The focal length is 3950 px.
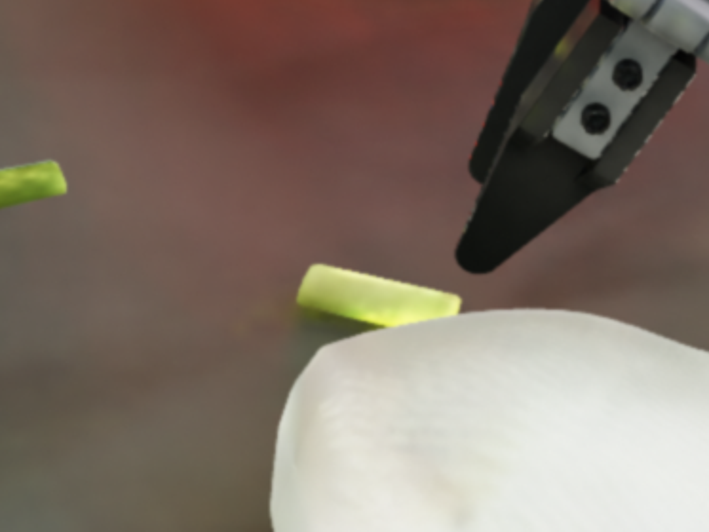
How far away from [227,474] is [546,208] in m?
0.075

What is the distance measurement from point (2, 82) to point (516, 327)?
19.6 centimetres

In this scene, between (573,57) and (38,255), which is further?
(38,255)

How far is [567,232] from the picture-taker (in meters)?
0.788

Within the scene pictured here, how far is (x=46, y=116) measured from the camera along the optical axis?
2.584 ft

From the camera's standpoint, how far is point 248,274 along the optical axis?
0.746 metres

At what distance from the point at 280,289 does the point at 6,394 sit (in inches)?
2.88

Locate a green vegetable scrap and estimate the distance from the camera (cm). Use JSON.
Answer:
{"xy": [337, 295], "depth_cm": 73.3}

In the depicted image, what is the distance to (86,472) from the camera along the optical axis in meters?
0.673

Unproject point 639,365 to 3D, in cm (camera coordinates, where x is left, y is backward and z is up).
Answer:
(-4.6, -63.6, -1.6)

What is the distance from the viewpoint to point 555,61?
2.248 feet

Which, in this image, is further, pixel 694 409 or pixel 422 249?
pixel 422 249

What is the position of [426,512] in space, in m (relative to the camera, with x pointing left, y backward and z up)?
(-0.011, -0.611, -0.038)

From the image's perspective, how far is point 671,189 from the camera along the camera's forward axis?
815mm

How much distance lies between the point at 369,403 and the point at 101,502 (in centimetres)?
7.0

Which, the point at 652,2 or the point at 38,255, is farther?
the point at 38,255

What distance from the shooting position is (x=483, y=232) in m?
0.706

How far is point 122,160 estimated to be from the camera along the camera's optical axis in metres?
0.777
